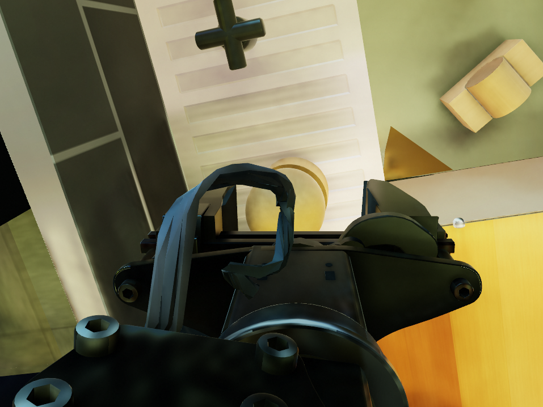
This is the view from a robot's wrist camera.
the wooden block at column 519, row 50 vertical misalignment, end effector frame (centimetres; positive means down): -7.0
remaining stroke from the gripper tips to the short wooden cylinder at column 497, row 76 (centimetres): 9.7
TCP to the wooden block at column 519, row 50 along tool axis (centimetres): 10.8
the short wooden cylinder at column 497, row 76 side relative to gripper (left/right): right
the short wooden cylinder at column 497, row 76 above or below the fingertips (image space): above
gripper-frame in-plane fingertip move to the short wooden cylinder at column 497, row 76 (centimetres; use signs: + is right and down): 12.4, -5.4
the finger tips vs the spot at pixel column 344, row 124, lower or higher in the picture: lower
